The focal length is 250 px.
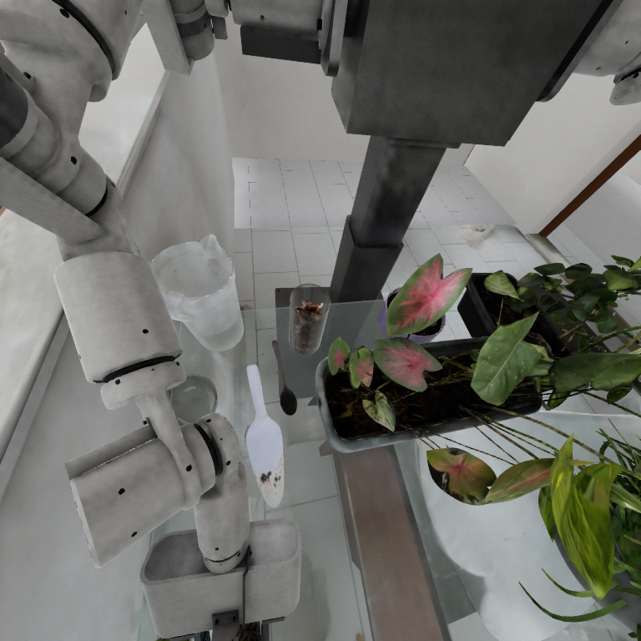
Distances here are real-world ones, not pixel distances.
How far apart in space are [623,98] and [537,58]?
0.267 metres

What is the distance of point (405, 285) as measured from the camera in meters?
0.373

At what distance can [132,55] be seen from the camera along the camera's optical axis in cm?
67.9

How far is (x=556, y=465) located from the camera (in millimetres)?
221

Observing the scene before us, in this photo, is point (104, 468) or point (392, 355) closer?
point (104, 468)

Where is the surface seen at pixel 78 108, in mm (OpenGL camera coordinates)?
(-190, 166, -196)

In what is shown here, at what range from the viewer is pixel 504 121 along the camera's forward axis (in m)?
0.423

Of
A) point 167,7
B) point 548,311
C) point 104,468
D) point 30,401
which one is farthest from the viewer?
point 548,311

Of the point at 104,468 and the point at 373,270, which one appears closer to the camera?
the point at 104,468

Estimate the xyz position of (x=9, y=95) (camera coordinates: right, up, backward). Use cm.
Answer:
(-18.6, 13.4, -14.9)

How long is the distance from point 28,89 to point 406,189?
1.779 feet

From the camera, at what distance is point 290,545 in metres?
0.277

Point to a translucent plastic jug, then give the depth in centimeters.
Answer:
[209, 284], 54.9 centimeters

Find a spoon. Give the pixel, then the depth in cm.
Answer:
(287, 404), 53.9 cm

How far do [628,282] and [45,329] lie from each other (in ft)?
2.971

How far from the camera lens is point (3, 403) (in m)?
0.213

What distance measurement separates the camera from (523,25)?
0.329 metres

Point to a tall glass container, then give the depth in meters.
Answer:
(300, 335), 0.525 meters

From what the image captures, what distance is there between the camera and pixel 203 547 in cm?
24.3

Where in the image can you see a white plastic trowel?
(259, 445)

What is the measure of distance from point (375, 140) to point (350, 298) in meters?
0.436

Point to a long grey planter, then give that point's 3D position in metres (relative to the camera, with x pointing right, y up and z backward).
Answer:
(491, 370), at (0.203, -0.060, -0.297)
